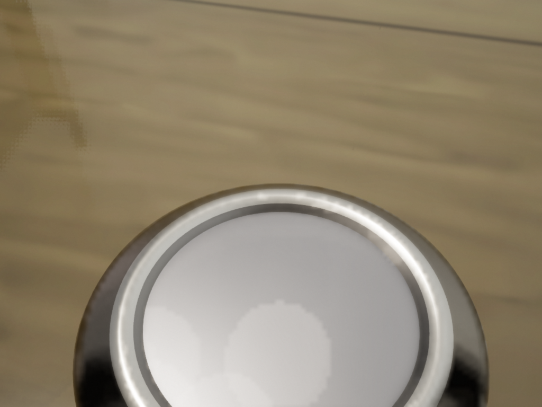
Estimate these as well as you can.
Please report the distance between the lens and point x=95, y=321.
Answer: 3.5 inches
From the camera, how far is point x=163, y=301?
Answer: 3.6 inches
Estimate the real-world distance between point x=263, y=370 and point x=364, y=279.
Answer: 0.9 inches
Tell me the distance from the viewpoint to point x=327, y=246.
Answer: 3.8 inches
